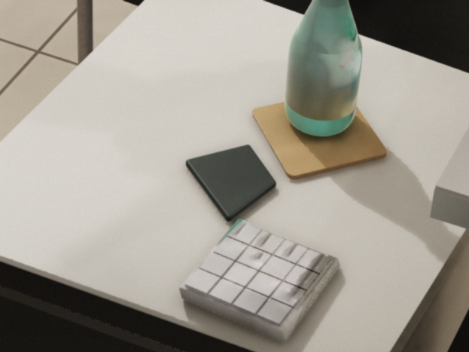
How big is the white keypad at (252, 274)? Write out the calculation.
True size ≈ 9.7 cm
Endpoints: (206, 255), (313, 301)
Size in the image = √((313 - 206)² + (301 - 255)²) = 116 px
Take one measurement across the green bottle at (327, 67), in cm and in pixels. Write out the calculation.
True size ≈ 6.7 cm
Endpoints: (286, 64), (361, 70)
Size in the image = √((361 - 286)² + (70 - 64)²) = 75 px
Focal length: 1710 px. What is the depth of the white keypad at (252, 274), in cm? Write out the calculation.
Depth = focal length · true size / size in the image = 1710 · 9.7 / 116 = 143.0 cm
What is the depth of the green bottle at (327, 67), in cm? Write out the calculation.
Depth = focal length · true size / size in the image = 1710 · 6.7 / 75 = 152.8 cm
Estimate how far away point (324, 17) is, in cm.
147.3
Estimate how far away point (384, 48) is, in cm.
166.5
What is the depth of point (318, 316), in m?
1.396
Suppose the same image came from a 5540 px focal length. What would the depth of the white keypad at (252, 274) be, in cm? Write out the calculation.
Depth = focal length · true size / size in the image = 5540 · 9.7 / 116 = 463.3 cm
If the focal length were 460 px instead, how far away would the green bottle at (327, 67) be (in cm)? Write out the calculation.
Depth = focal length · true size / size in the image = 460 · 6.7 / 75 = 41.1 cm
